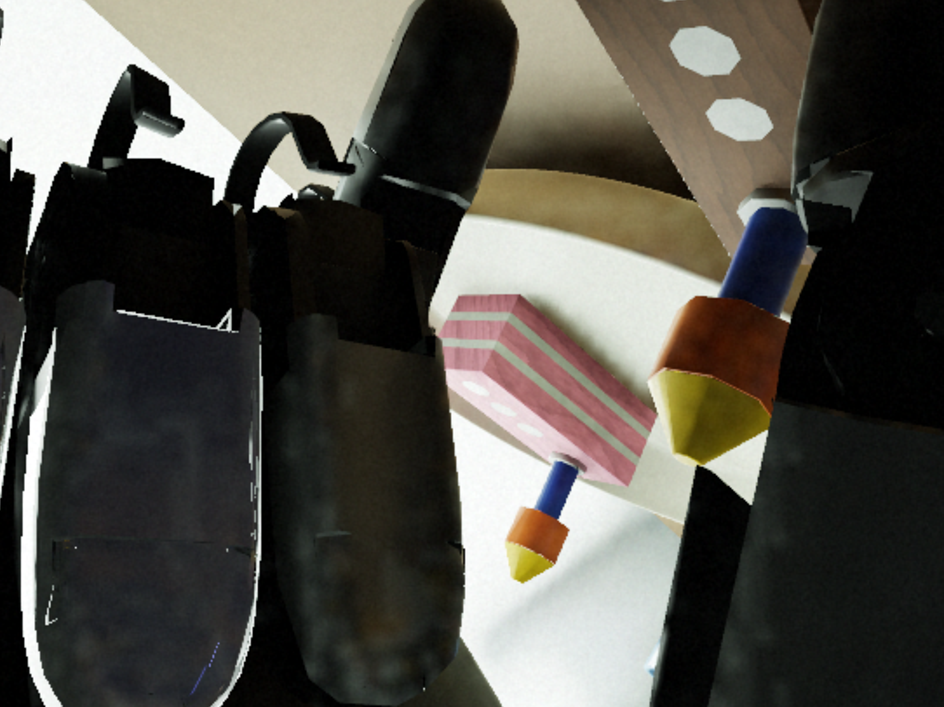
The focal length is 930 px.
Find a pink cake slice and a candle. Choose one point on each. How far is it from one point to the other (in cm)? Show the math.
Pink cake slice: at (509, 354), depth ≈ 28.3 cm
Candle: at (525, 540), depth ≈ 30.2 cm
Offset in the image plane ≈ 6.2 cm
Depth offset = 30.2 - 28.3 = 1.9 cm
Straight-line distance = √(offset in the image plane² + depth offset²) = √(6.2² + 1.9²) = 6.5 cm
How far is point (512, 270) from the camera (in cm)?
27.3
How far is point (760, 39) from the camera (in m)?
0.119
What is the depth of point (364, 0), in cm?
20.1
